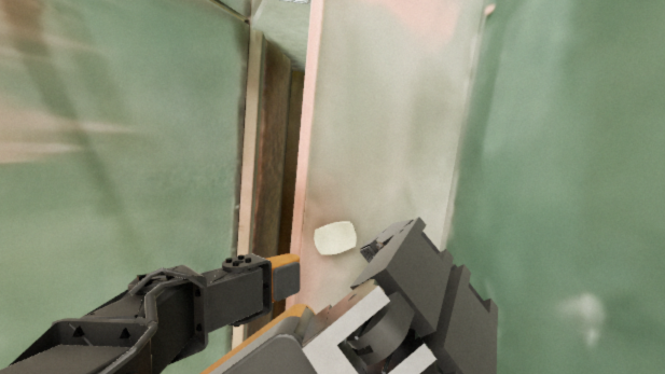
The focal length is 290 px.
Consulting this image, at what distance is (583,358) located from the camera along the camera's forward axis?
11.9 cm

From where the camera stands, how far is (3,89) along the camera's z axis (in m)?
0.24

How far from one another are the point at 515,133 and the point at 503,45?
2.48 inches

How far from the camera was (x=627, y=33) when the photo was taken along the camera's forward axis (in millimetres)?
114

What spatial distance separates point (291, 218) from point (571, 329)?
720 mm

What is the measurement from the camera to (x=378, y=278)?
9.8cm

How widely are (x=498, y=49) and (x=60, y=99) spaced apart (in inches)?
14.77

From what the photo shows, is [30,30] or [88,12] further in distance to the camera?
[88,12]

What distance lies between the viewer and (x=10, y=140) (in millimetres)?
253

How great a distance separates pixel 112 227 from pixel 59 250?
0.05 metres

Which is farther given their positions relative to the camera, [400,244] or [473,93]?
[473,93]

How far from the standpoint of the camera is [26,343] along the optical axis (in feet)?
0.93

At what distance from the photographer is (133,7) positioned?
1.057 feet

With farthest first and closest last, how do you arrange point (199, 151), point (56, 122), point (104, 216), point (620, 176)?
point (199, 151)
point (104, 216)
point (56, 122)
point (620, 176)

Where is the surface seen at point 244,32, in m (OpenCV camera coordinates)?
(-0.141, -0.247, 0.474)

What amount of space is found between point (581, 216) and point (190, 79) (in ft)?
1.43

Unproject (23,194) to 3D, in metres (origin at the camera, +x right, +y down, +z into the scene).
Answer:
(-0.276, 0.007, 0.266)

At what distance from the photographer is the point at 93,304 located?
1.093 feet

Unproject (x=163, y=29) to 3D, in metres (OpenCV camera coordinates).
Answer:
(-0.203, -0.188, 0.356)

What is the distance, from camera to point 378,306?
0.08 meters

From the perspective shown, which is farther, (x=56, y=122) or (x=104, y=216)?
(x=104, y=216)

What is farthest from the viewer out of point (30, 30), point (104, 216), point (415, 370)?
point (104, 216)

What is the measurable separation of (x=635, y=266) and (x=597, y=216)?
0.89 inches
